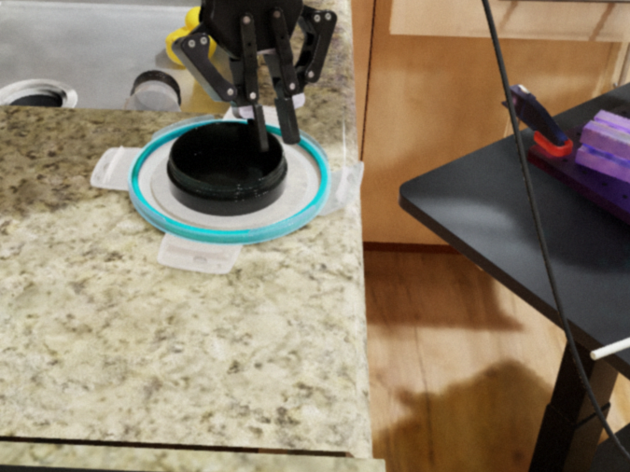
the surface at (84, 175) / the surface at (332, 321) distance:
25.6 cm
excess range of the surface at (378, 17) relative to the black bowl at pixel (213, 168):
83.1 cm
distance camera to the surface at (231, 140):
80.8 cm
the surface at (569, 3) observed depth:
131.2 cm
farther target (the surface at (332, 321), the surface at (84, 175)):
The surface at (84, 175)
